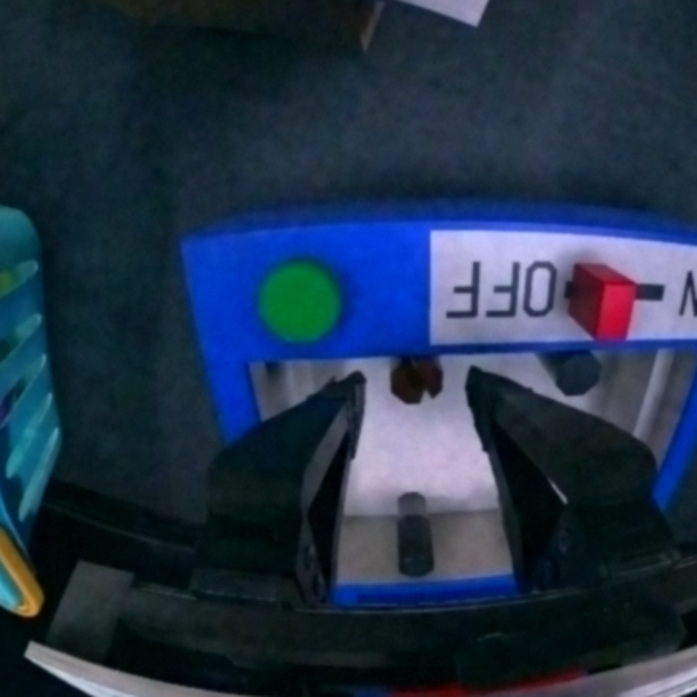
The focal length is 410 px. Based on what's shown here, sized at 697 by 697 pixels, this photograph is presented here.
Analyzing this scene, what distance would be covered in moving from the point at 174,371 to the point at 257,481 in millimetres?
175

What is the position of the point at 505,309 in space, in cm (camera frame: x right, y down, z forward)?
(4.8, -1.2, 12.0)

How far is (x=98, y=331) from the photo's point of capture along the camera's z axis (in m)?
0.220

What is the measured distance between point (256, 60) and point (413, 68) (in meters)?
0.070

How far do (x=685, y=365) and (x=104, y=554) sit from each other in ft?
1.279

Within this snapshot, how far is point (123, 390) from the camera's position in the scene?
9.31 inches

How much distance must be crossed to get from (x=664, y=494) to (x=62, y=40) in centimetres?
39.7

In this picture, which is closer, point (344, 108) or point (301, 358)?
point (301, 358)

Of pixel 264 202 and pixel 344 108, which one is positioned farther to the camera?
pixel 264 202

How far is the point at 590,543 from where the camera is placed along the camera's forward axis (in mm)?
60

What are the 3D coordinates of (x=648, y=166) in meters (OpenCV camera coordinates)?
(0.145, -0.094, 0.153)

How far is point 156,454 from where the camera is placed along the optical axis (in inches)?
10.14

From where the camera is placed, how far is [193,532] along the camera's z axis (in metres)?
0.273

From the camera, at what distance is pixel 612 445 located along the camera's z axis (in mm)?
71

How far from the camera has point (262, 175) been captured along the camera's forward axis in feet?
0.580

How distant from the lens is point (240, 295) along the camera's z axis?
0.126 m

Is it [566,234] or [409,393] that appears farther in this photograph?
[409,393]

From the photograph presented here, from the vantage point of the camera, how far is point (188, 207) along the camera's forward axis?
185 millimetres

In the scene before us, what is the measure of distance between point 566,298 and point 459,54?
11.9cm

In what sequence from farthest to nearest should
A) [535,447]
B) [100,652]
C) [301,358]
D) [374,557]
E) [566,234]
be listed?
1. [374,557]
2. [301,358]
3. [566,234]
4. [535,447]
5. [100,652]

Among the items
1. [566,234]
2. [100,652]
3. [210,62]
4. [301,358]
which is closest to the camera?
[100,652]

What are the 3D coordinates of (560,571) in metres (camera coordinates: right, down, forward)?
(0.044, 0.048, 0.071)

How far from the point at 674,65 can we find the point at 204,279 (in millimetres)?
238
